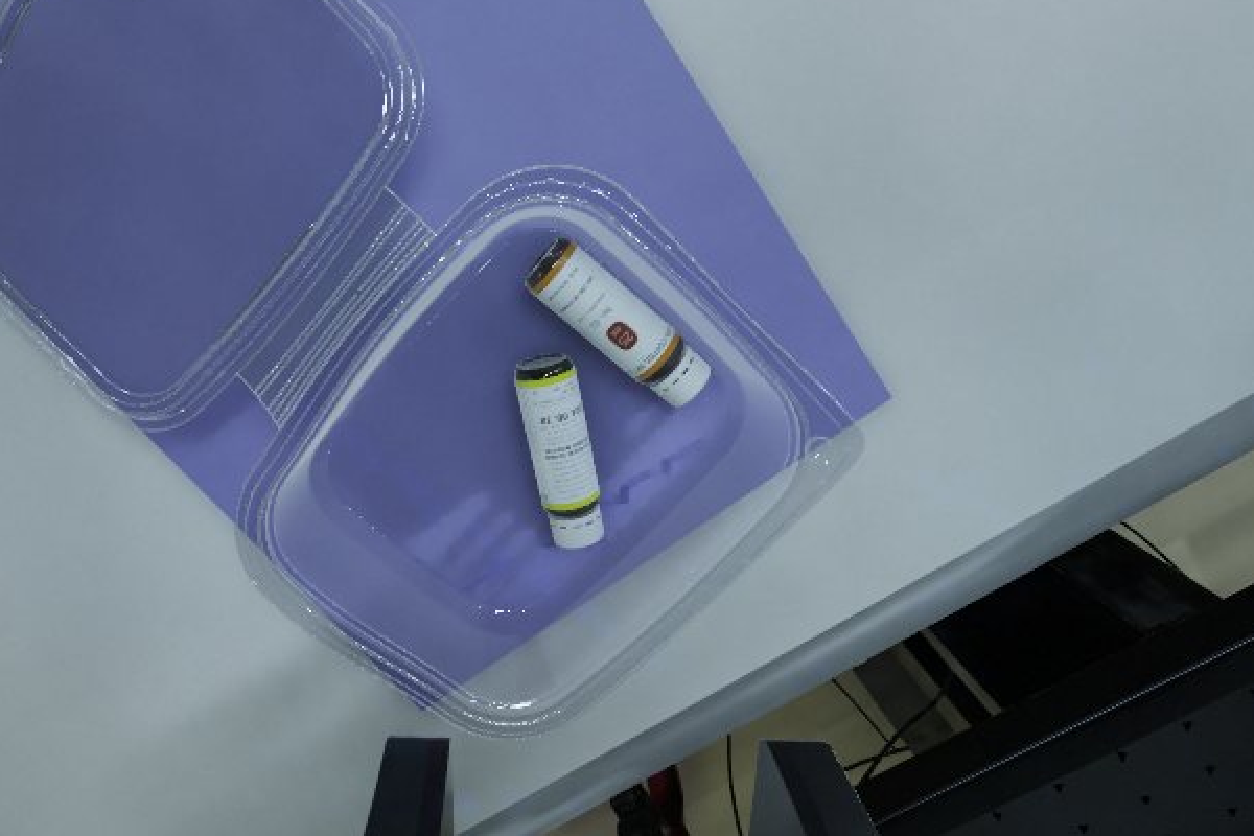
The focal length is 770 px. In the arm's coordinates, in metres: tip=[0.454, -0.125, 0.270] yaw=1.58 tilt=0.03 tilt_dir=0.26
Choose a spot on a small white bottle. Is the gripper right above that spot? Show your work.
Small white bottle: pixel (552, 444)
Where the gripper would land: (537, 351)
Offset right in the image ~ 0.005 m
Offset up in the image ~ -0.031 m
Image right, in the arm's axes = (cos(yaw), sin(yaw)) = (cos(1.58), sin(1.58)) = (-0.009, 1.000)
Image up, in the arm's axes = (-sin(yaw), cos(yaw)) = (-1.000, -0.009)
Move = offset right * image right + offset up * image up = 0.005 * (-0.009, 1.000) + (-0.031) * (-1.000, -0.009) = (0.031, 0.005) m
New position = tip + move = (0.454, -0.125) + (0.031, 0.005) = (0.485, -0.120) m
Length of the move = sqrt(0.031**2 + 0.005**2) = 0.031 m
Lined up (within 0.02 m)? 0.031 >= 0.02, so no
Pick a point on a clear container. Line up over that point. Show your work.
Clear container: pixel (224, 90)
Where the gripper would land: (537, 351)
Offset right in the image ~ -0.106 m
Offset up in the image ~ 0.094 m
Image right, in the arm's axes = (cos(yaw), sin(yaw)) = (cos(1.58), sin(1.58)) = (-0.009, 1.000)
Image up, in the arm's axes = (-sin(yaw), cos(yaw)) = (-1.000, -0.009)
Move = offset right * image right + offset up * image up = -0.106 * (-0.009, 1.000) + 0.094 * (-1.000, -0.009) = (-0.093, -0.107) m
New position = tip + move = (0.454, -0.125) + (-0.093, -0.107) = (0.361, -0.232) m
Length of the move = sqrt((-0.093)**2 + (-0.107)**2) = 0.142 m
Lined up to begin with (within 0.02 m)? 0.142 >= 0.02, so no
